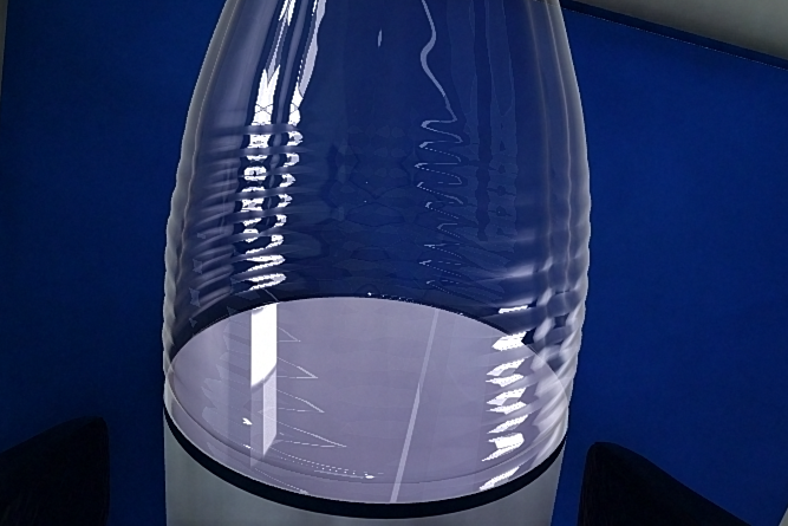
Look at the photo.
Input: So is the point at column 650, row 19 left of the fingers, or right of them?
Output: Right
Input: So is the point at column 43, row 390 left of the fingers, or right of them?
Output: Left
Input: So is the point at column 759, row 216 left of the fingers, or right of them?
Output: Right
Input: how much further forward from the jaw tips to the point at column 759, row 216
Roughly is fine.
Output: 2 centimetres
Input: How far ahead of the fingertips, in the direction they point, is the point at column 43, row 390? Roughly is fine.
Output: 2 centimetres
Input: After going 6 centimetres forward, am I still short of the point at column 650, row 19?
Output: Nope
